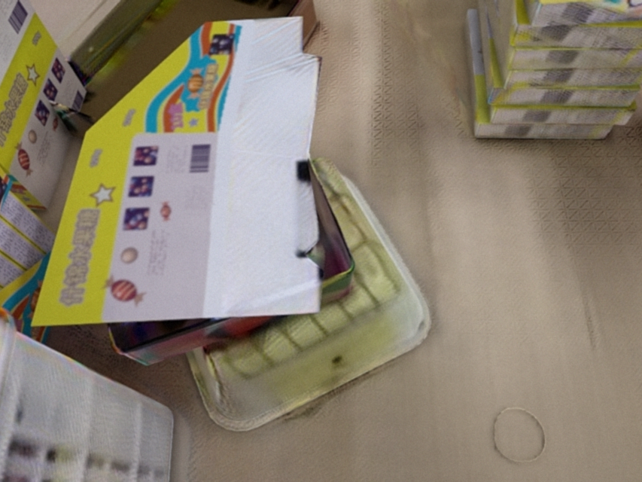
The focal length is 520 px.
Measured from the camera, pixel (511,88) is 23.0 inches away.
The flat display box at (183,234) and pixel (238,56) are 8.6 inches apart.
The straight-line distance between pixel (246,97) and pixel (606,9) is 14.1 inches.
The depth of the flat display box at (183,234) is 18.2 inches.
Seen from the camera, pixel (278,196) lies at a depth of 18.7 inches.
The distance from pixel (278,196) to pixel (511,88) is 12.0 inches.
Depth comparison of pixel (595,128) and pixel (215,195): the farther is pixel (595,128).
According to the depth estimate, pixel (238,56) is 21.9 inches from the camera.
